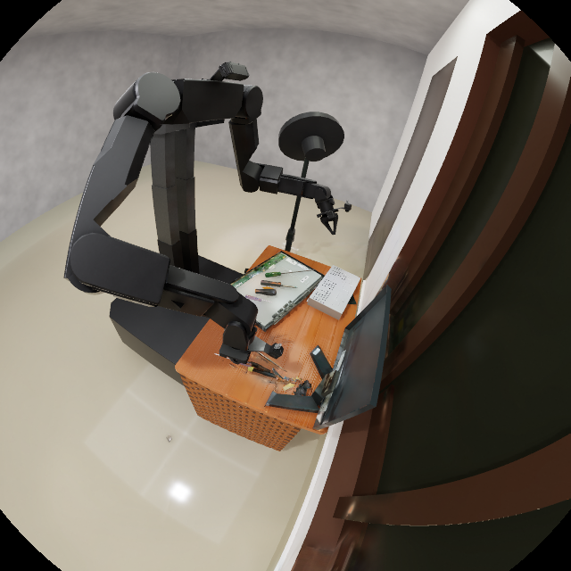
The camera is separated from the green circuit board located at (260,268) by 98.1 cm.
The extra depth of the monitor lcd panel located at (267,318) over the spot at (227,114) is 21.4 cm.
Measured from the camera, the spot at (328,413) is 56.0 cm away.
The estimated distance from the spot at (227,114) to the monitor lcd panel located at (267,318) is 64.5 cm.
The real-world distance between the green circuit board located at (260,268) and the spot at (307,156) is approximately 57.8 cm.
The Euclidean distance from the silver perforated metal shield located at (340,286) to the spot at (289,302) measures 22.8 cm.
